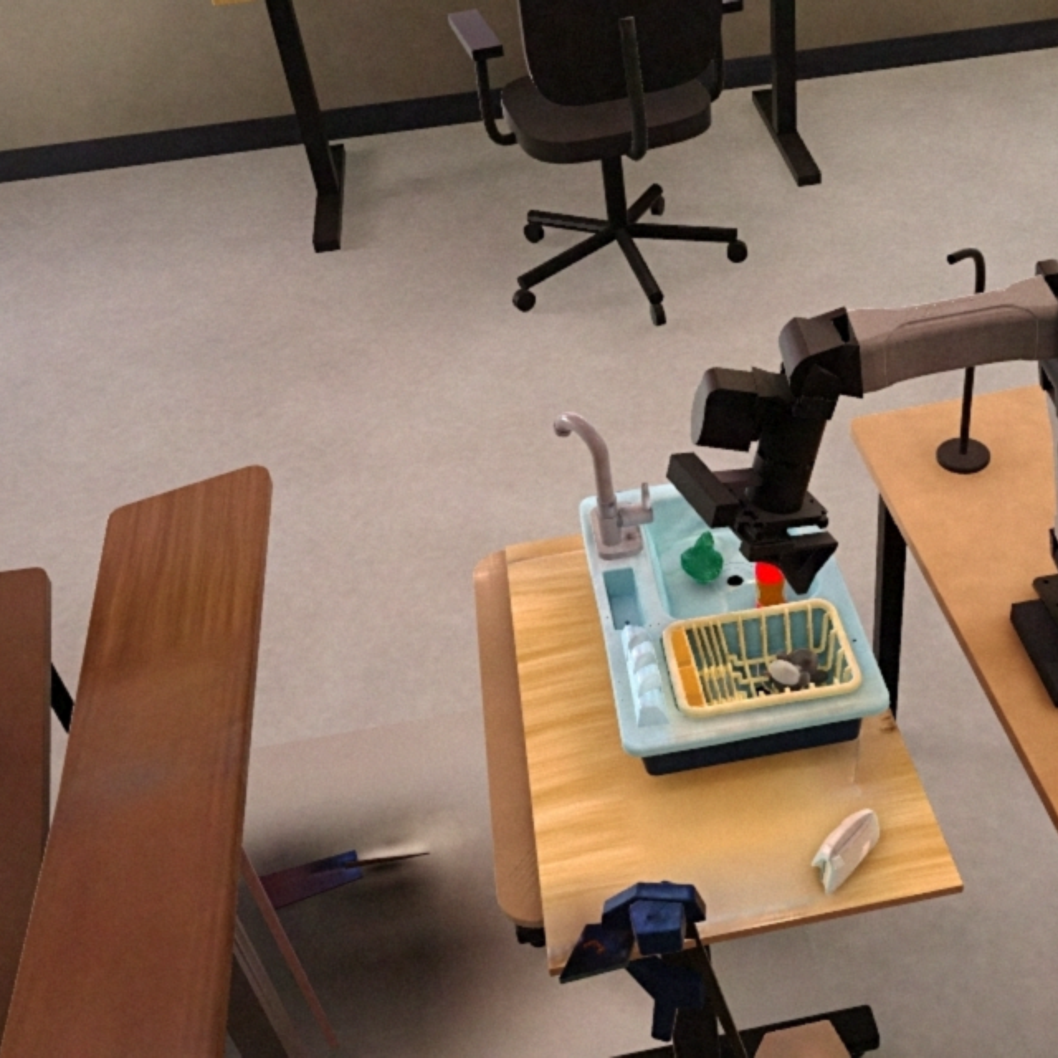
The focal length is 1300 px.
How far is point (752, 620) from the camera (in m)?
1.38
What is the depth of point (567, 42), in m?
2.84
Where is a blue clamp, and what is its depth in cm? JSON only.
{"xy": [627, 916], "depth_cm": 116.0}
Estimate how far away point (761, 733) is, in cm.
127.1
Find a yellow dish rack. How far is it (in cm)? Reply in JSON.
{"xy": [688, 670], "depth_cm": 132.5}
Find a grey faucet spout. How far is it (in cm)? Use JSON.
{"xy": [625, 516], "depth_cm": 144.5}
